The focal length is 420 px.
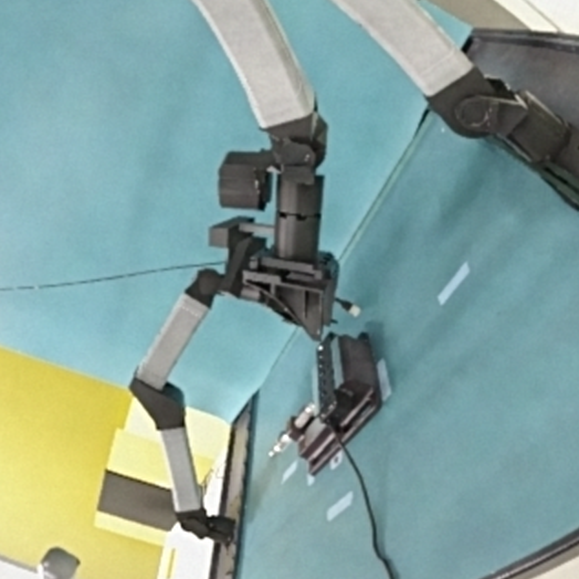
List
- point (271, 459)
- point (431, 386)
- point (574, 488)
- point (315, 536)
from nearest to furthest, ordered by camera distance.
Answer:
1. point (574, 488)
2. point (431, 386)
3. point (315, 536)
4. point (271, 459)

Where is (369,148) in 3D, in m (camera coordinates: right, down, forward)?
(0.163, -0.287, 0.821)

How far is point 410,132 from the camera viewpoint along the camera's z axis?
31.03 inches

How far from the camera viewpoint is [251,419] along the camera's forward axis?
1.064 meters

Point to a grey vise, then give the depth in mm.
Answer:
[346, 353], 602 mm

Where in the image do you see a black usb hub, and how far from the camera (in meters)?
[331, 400], 0.559 meters

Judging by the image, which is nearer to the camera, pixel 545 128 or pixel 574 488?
pixel 574 488

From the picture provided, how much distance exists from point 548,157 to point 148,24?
27.21 inches

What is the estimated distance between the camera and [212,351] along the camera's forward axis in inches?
43.30

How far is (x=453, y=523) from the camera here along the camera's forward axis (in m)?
0.327

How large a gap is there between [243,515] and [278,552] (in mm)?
243

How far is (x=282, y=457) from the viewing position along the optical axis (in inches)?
31.03

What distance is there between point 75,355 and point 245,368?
0.500 metres

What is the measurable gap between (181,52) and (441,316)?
2.131ft

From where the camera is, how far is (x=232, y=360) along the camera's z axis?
111.4 cm

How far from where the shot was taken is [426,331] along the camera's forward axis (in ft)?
1.707

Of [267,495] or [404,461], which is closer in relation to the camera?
[404,461]

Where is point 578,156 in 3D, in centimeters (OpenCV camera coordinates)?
(28.5, -15.1, 34.9)

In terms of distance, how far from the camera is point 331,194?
2.874ft
